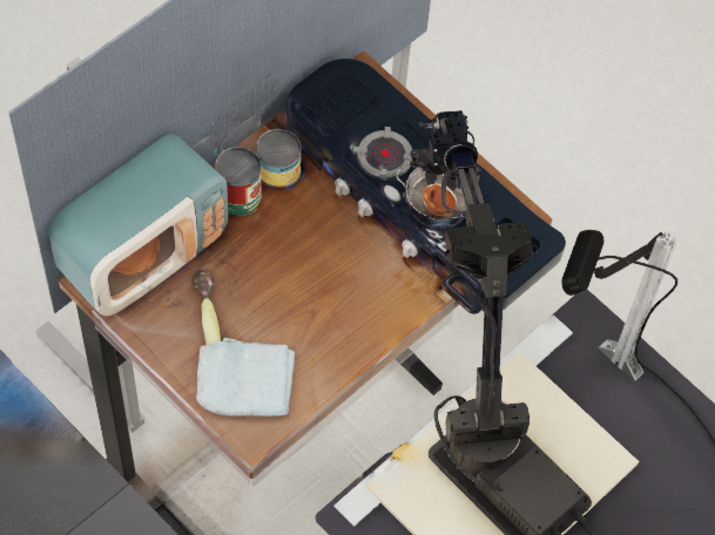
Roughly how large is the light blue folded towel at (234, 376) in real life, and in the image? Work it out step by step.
Actual span ≈ 12.9 cm
Endpoints: (197, 373), (291, 383)
Span in the image = √((291 − 197)² + (383 − 373)²) = 95 px
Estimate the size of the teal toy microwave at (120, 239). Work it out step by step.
Actual span ≈ 25.0 cm
Endpoints: (68, 278), (214, 169)
Span in the image = √((214 − 68)² + (278 − 169)²) = 182 px
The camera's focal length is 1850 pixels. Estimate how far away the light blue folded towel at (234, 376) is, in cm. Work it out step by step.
Distance from the camera = focal length × actual span ÷ span in the image = 1850 × 12.9 ÷ 95 = 251.2 cm
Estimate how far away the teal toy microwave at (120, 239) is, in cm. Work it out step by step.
Distance from the camera = focal length × actual span ÷ span in the image = 1850 × 25.0 ÷ 182 = 254.1 cm
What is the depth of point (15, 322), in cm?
331.5
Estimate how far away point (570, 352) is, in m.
2.62
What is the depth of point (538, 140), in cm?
358.8
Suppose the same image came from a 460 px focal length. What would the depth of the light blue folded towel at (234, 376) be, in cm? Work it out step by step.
Distance from the camera = focal length × actual span ÷ span in the image = 460 × 12.9 ÷ 95 = 62.5 cm
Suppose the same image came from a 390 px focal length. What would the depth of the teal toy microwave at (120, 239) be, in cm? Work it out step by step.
Distance from the camera = focal length × actual span ÷ span in the image = 390 × 25.0 ÷ 182 = 53.6 cm
